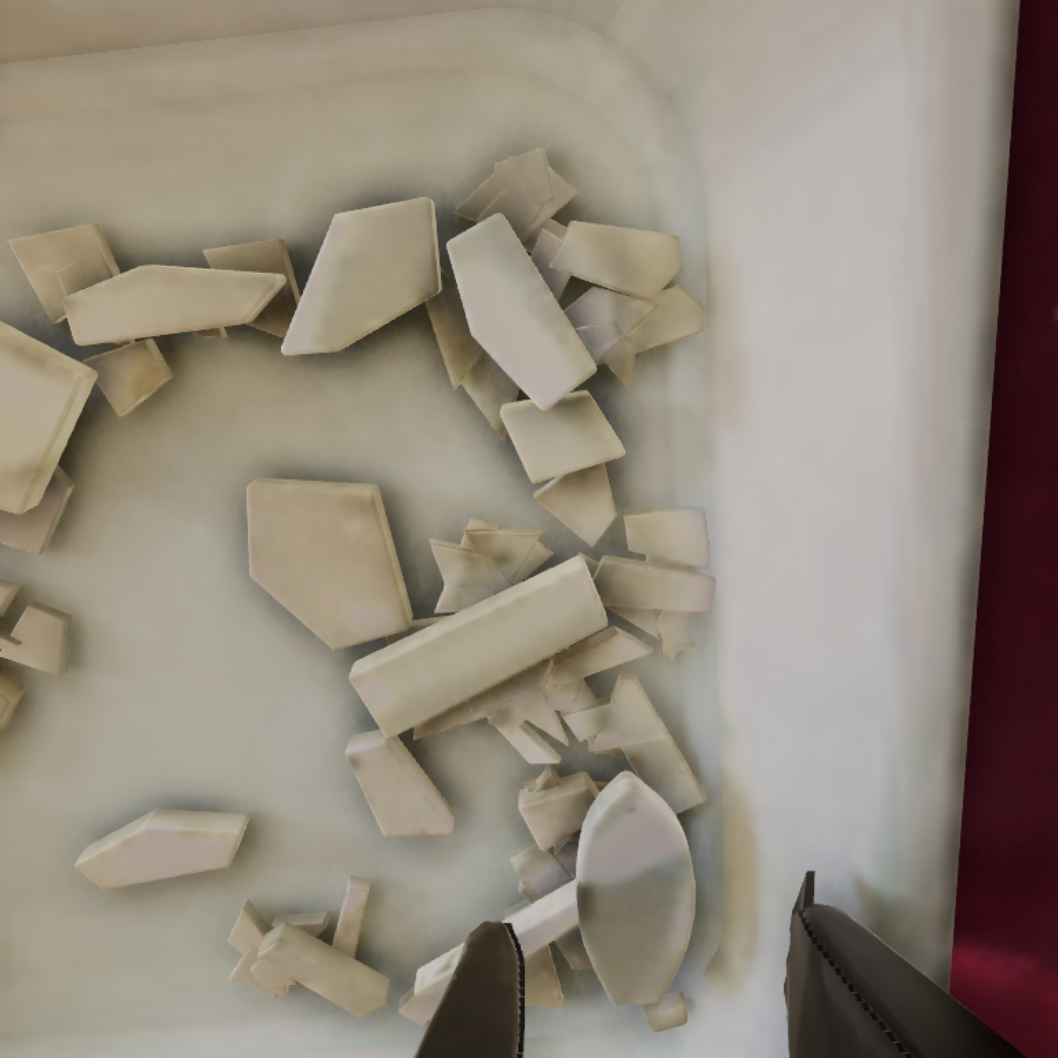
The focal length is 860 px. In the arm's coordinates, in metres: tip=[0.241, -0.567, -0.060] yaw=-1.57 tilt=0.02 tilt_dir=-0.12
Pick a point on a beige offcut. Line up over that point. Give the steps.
Beige offcut: at (334, 572)
Spot straight below the gripper: (636, 873)
Error right in the image ≈ -0.031 m
Error up in the image ≈ 0.033 m
Image right, in the arm's axes = (cos(yaw), sin(yaw)) = (cos(-1.57), sin(-1.57)) = (0.001, -1.000)
Image up, in the arm's axes = (-sin(yaw), cos(yaw)) = (1.000, 0.001)
Move = error right * image right + error up * image up = -0.031 * (0.001, -1.000) + 0.033 * (1.000, 0.001) = (0.033, 0.031) m
New position = tip + move = (0.241, -0.567) + (0.033, 0.031) = (0.274, -0.536) m
Distance to move = sqrt(0.033^2 + 0.031^2) = 0.045 m
Lined up already (within 0.02 m)? 0.045 >= 0.02, so no
